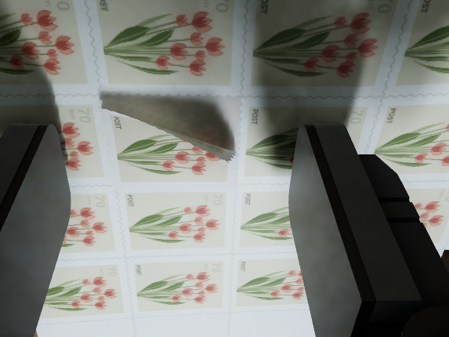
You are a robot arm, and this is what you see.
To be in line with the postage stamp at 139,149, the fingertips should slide 0.8 cm to the left.
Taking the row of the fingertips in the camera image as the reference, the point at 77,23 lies above it.
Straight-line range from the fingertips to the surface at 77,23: 3.1 cm.
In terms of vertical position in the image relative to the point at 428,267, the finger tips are further up.
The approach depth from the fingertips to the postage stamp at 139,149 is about 1.1 cm.
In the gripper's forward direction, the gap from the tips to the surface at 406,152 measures 1.2 cm.
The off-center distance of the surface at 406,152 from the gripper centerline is 4.4 cm to the right.
